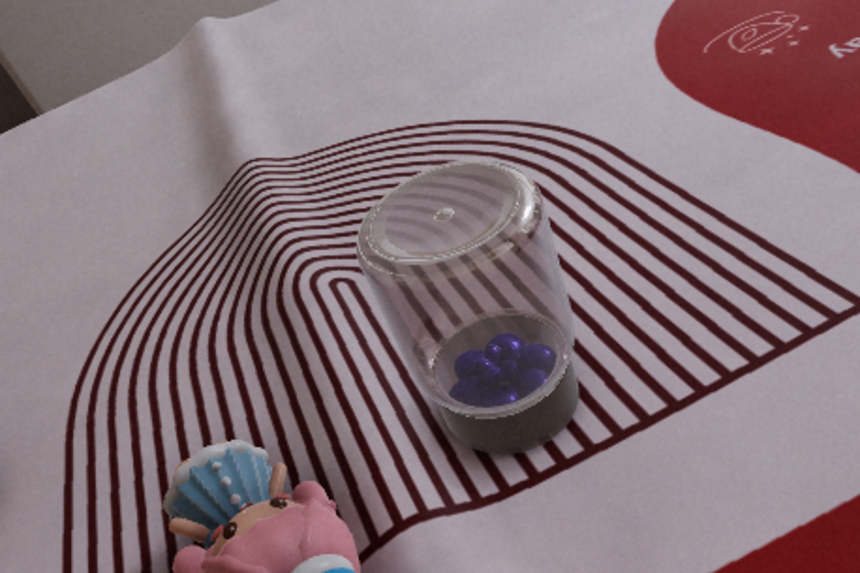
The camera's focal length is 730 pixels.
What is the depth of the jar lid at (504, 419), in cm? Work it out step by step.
Real size ≈ 3.1 cm
Edges: (456, 436), (577, 396)
Size in the image = √((577 − 456)² + (436 − 396)²) = 127 px
Distance from the camera = focal length × real size / size in the image = 730 × 3.1 / 127 = 17.8 cm
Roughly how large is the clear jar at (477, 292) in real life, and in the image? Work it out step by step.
Real size ≈ 5.8 cm
Edges: (425, 171), (527, 408)
Size in the image = √((527 − 425)² + (408 − 171)²) = 258 px
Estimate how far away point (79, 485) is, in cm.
22.3
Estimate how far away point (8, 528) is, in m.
0.220
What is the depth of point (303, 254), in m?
0.261
